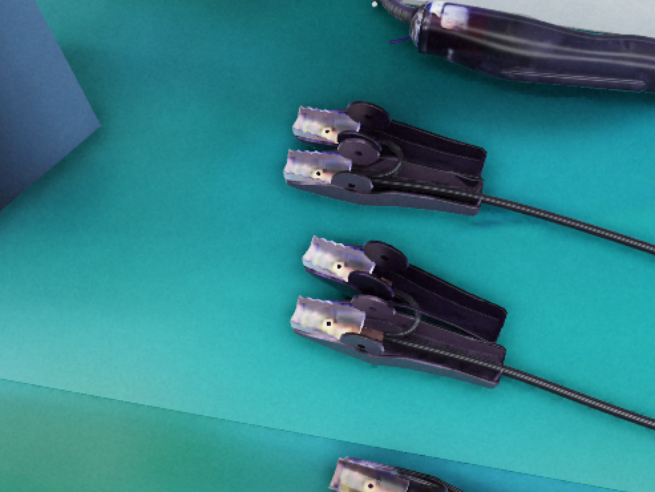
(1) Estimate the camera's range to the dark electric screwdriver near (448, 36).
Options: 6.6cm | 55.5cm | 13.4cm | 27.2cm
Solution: 55.5cm
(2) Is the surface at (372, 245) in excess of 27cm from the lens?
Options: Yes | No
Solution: Yes
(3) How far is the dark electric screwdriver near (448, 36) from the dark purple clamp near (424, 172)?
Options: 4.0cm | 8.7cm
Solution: 8.7cm
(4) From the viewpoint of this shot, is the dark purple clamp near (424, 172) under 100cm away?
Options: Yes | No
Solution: Yes
